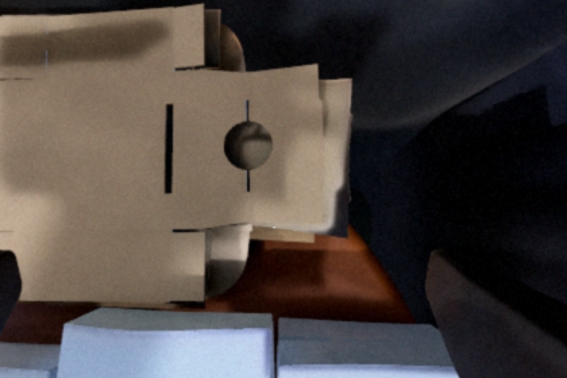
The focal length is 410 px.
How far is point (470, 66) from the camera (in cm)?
36.9
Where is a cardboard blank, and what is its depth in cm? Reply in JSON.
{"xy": [99, 207], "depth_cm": 18.3}
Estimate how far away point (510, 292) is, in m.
0.065
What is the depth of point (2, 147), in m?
0.192
